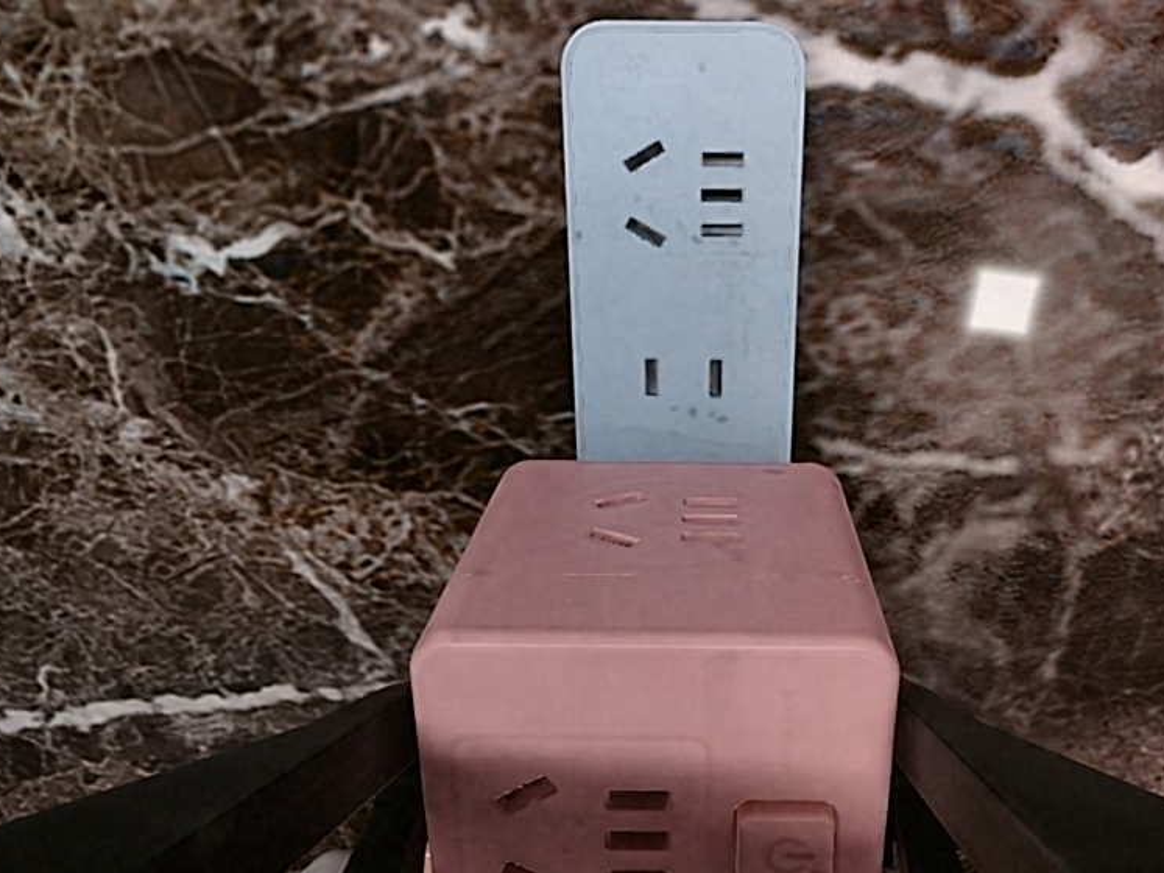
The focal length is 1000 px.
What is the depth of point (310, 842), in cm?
10.4
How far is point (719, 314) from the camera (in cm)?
19.2
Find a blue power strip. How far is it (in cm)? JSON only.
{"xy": [701, 247], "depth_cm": 18.8}
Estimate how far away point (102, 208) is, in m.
0.214
